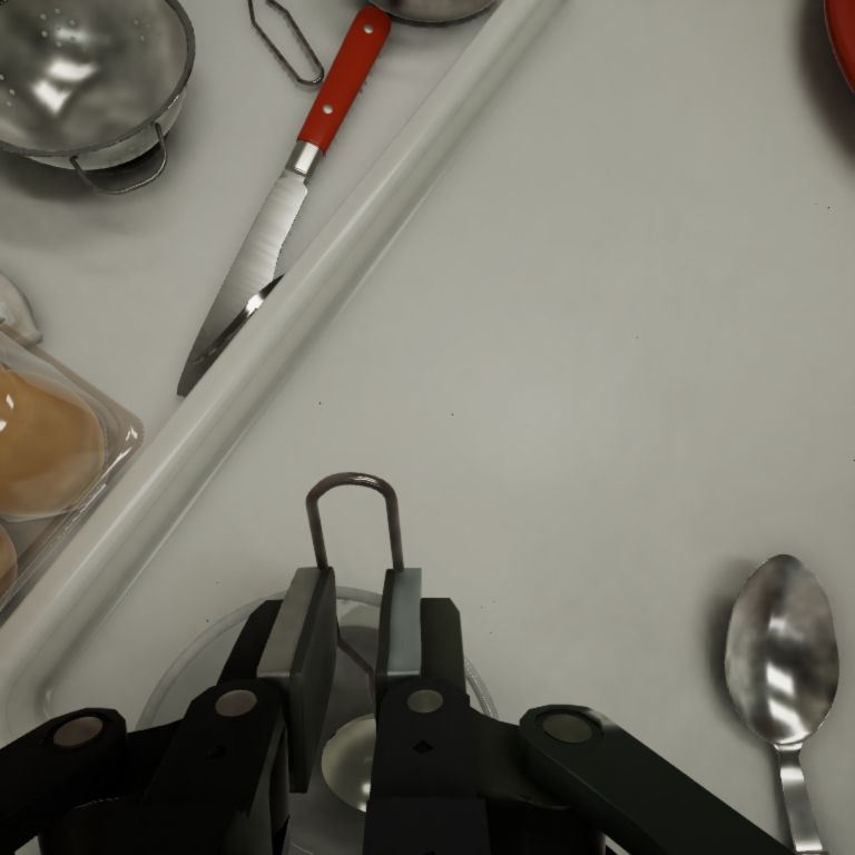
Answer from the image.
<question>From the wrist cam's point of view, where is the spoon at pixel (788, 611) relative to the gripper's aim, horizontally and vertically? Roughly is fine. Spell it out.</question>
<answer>Fourteen centimetres right, six centimetres down</answer>
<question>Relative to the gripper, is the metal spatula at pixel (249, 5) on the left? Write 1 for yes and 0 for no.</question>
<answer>1</answer>
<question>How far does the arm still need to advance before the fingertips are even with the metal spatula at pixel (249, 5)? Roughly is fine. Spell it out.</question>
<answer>Twenty-seven centimetres</answer>
